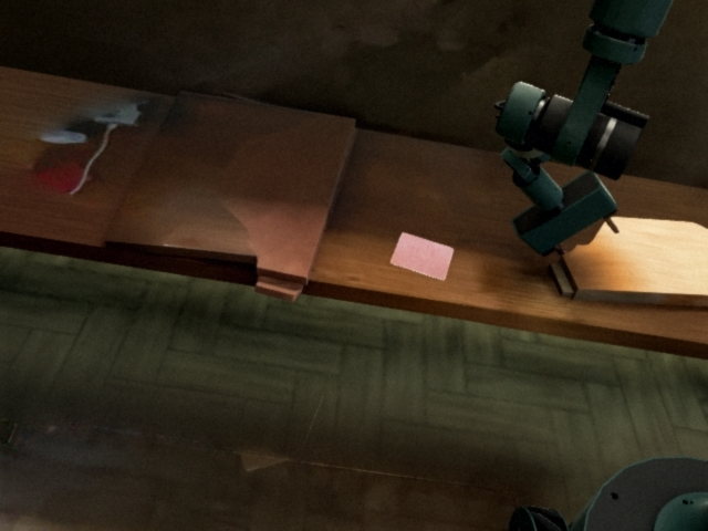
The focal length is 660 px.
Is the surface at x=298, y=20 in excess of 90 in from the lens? no
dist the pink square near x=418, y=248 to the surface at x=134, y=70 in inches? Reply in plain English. I'd say 28.4 in.
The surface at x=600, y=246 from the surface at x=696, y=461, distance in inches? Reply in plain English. Somewhere around 15.6 in.
